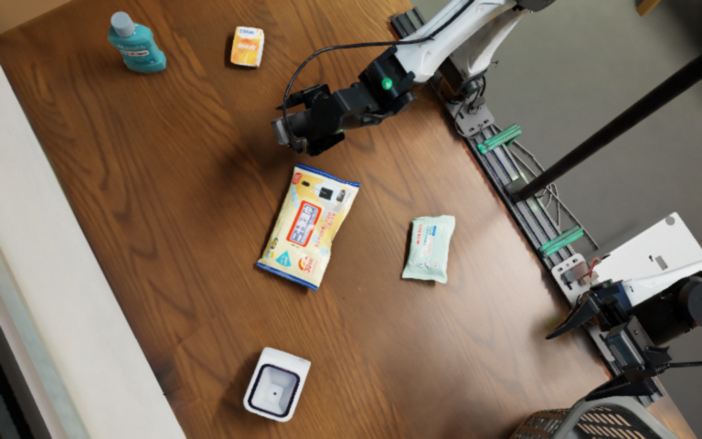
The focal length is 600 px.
Estimate how far from the lens pixel 447,276 is. I need it in inches. Answer: about 45.9 in
How far away from the viewer does the light green wet wipes pack at 436,234 sit in inches? Answer: about 45.3 in
Let me know the depth of the white barcode scanner at 281,390. I need it in inches. Answer: about 42.2 in
whats closer to the camera pixel 636,246 or the teal bottle at 147,60 Answer: the teal bottle at 147,60
the depth at pixel 461,251 in inches? Answer: about 46.3 in
Quick one: depth of pixel 154,295 in inches? Answer: about 44.6 in
Judging from the image, how far is the light green wet wipes pack at 436,234 from pixel 636,246 in inches? Answer: about 33.8 in
